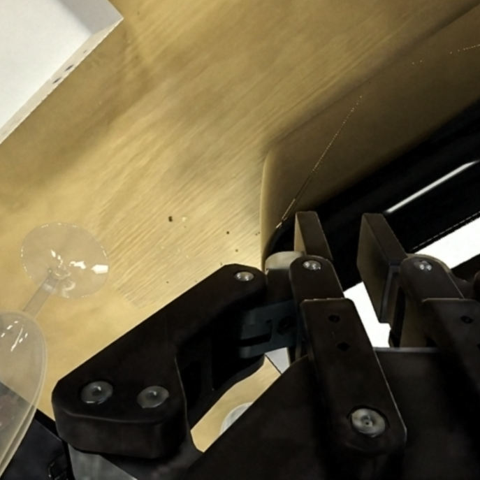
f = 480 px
My fingers reach the clear wine glass at (80, 256) once I move 7.3 in left, 5.0 in down and 8.8 in forward.
Lining my fingers up with pixel (196, 141) takes a sideways move of 3.0 in left.
Going by the hand-eye camera, the hand must shift toward pixel (73, 19) up.
Along the gripper's pointing direction, pixel (196, 141) lies ahead of the fingertips by 8.9 in.
The scene depth at pixel (73, 19) is 11.8 in.
